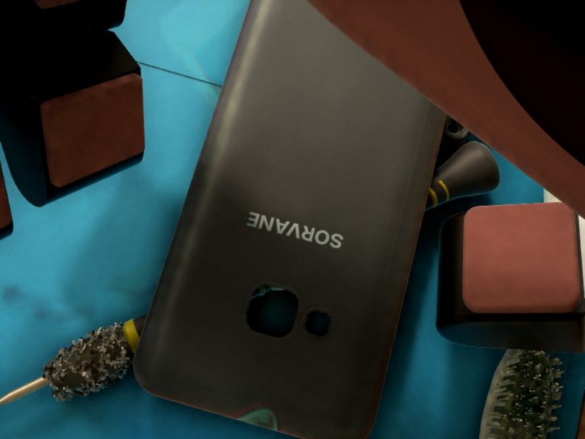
Can you tell how far the toothbrush at [508, 413] is from the camera?
a) 14.7 cm b) 7.2 cm c) 5.1 cm d) 10.3 cm
a) 14.7 cm
What's the depth of the point at [187, 236] in this frame?
a) 63.8 cm b) 7.6 cm c) 15.4 cm d) 31.4 cm
c) 15.4 cm
How far does the screwdriver at [69, 370] lie from the point of view of this shot?
a) 23.9 cm b) 37.4 cm c) 15.2 cm
c) 15.2 cm
How far does the camera sit from the black phone back cover at [313, 172]?
a) 15.7 cm b) 31.7 cm
a) 15.7 cm
Order the point at [495, 277] and the point at [269, 57] by distance to the camera: which is closest?
a) the point at [269, 57] b) the point at [495, 277]
b) the point at [495, 277]
Depth reading at the point at [245, 334]?
a) 35.9 cm b) 23.0 cm c) 9.5 cm d) 14.8 cm
d) 14.8 cm
